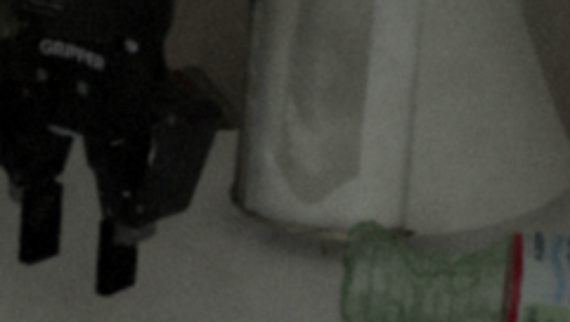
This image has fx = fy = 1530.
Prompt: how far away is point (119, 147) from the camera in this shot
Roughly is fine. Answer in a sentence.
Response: The depth of point (119, 147) is 0.70 meters.

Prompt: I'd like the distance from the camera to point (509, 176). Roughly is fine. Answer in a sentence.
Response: The z-distance from the camera to point (509, 176) is 0.96 meters.

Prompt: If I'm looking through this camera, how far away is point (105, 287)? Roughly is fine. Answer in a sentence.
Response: The range from the camera to point (105, 287) is 0.72 meters.

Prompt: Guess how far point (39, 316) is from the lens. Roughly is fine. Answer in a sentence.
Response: Looking through the camera, point (39, 316) is about 0.80 meters away.

